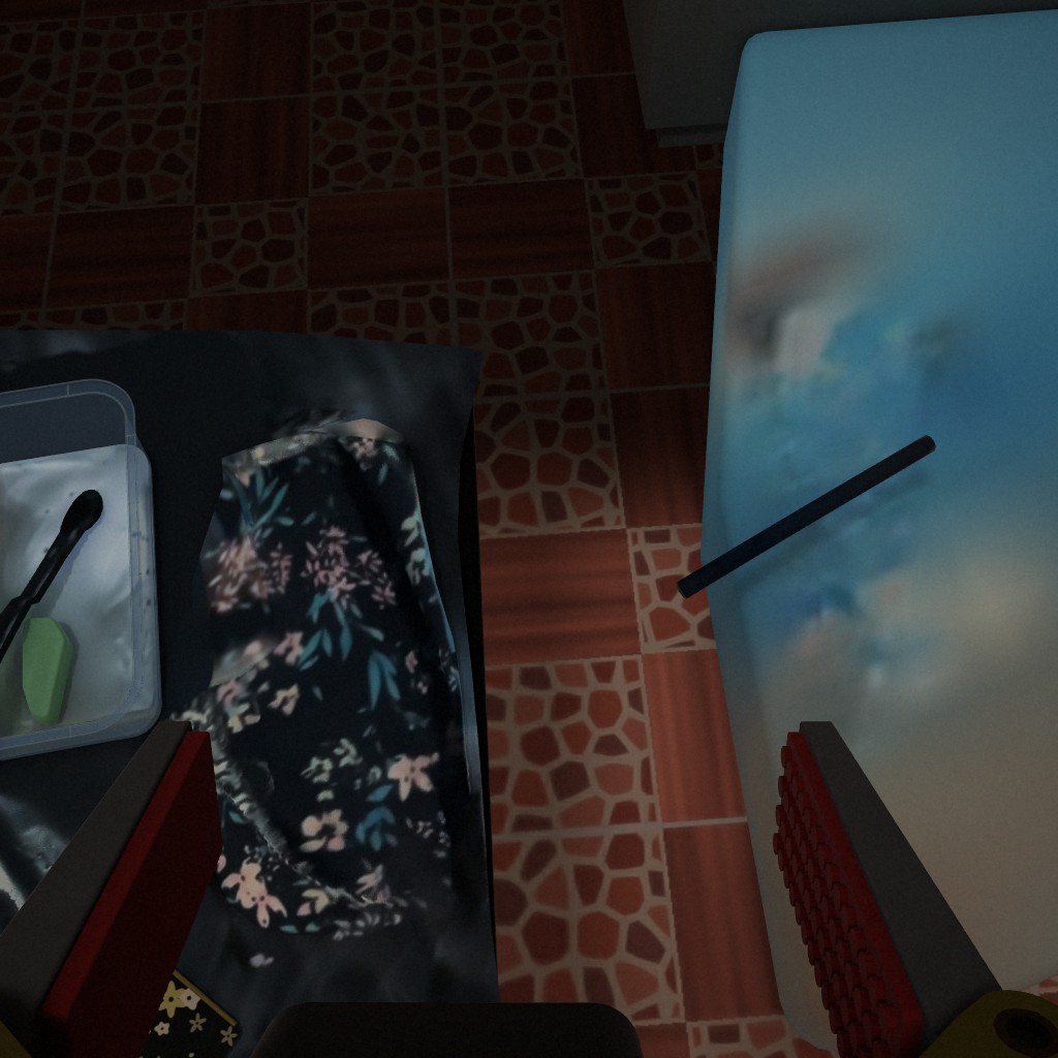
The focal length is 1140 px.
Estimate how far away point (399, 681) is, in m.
0.594
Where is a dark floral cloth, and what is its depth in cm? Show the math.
Pixel: (332, 726)
Edge pixels: (254, 446), (359, 914)
Span in pixels = sqrt((359 - 254)^2 + (914 - 446)^2) = 480 px
Physical span ≈ 25.5 cm
Distance from the camera = focal length * physical span / span in pixels = 1140 * 25.5 / 480 = 60.6 cm
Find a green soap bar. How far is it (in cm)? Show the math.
Pixel: (44, 641)
Edge pixels: (48, 617), (48, 725)
Span in pixels = 725 - 617 = 108 px
Physical span ≈ 5.6 cm
Distance from the camera = focal length * physical span / span in pixels = 1140 * 5.6 / 108 = 59.1 cm
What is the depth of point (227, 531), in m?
0.629
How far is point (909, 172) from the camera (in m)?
1.044
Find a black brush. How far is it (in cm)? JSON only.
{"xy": [90, 515], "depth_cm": 62.3}
